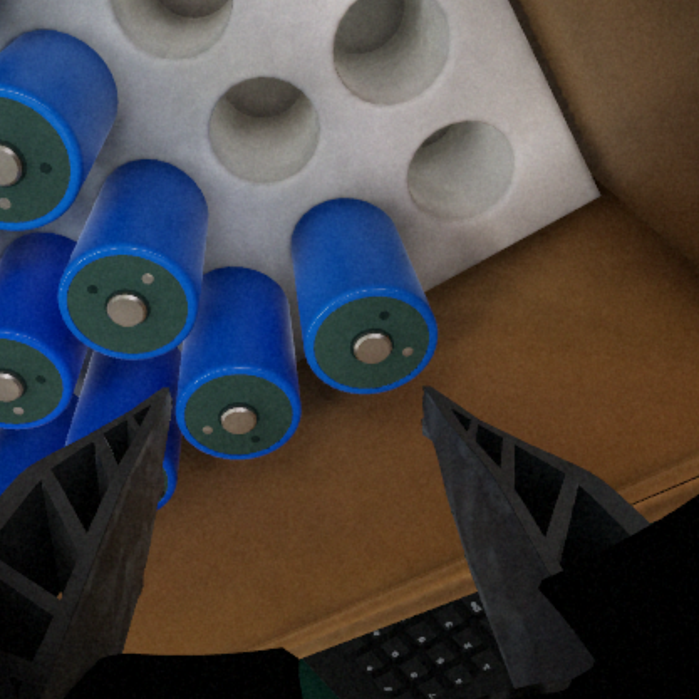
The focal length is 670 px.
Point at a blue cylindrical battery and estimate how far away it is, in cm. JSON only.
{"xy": [339, 243], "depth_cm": 21.4}
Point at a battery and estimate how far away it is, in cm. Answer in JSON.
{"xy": [2, 357], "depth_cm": 20.0}
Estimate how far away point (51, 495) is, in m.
0.10
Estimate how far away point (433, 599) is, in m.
0.18
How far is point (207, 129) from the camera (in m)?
0.23
